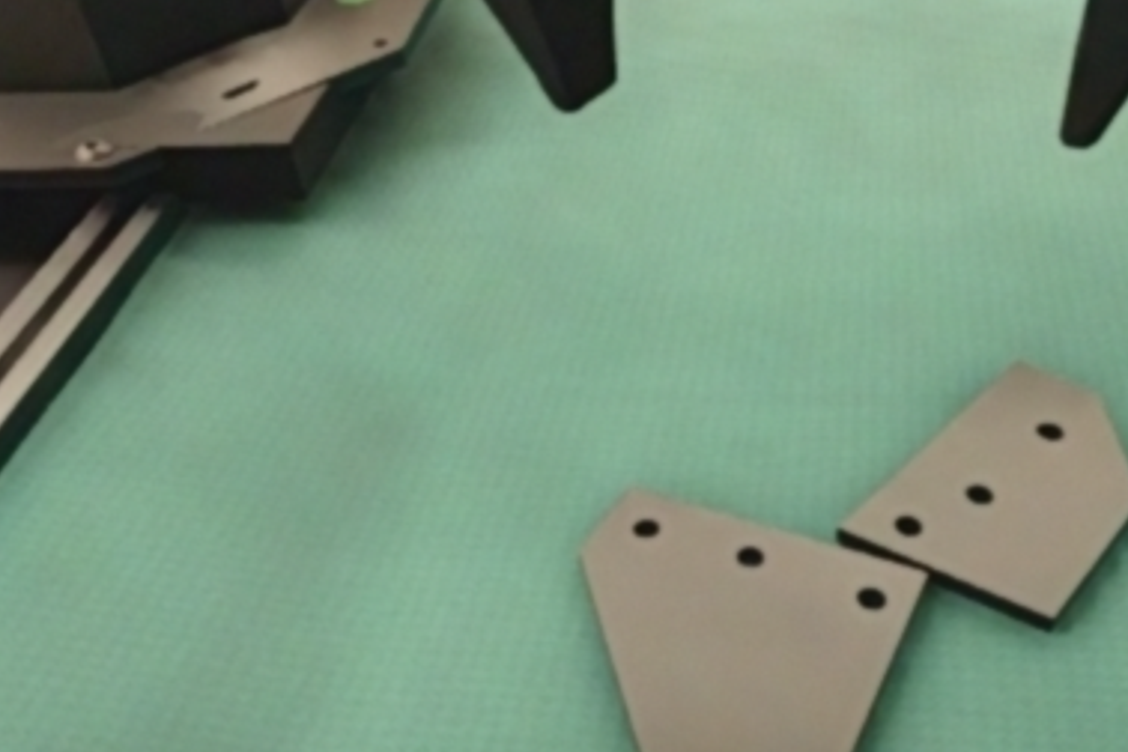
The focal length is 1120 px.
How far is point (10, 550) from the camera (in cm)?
20.6
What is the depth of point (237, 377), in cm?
24.4
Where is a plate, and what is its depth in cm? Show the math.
Location: (780, 708)
Edges: (588, 592), (873, 712)
Size in pixels = sqrt((873 - 588)^2 + (712 - 592)^2) = 309 px
Physical size: about 5.2 cm
Distance from the camera = focal length * physical size / size in pixels = 1120 * 5.2 / 309 = 18.8 cm
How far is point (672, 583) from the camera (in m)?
0.19
